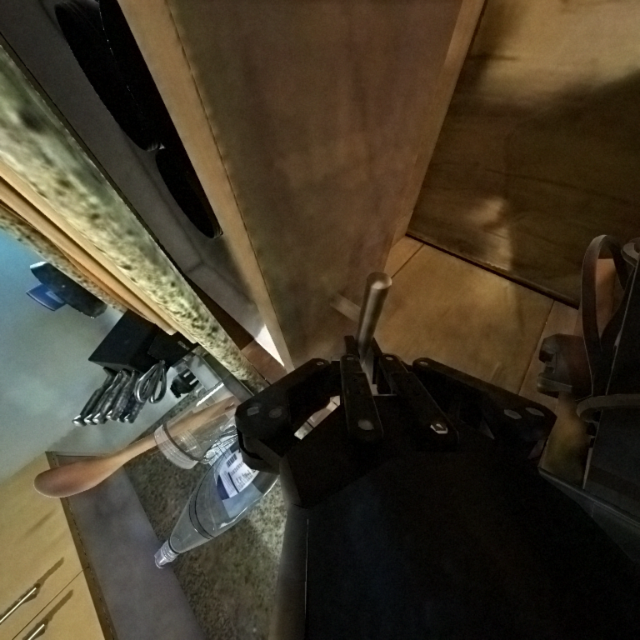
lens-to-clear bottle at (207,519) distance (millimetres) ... 368
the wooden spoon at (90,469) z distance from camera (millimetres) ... 348
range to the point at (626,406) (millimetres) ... 80
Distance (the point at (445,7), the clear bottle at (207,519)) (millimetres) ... 588
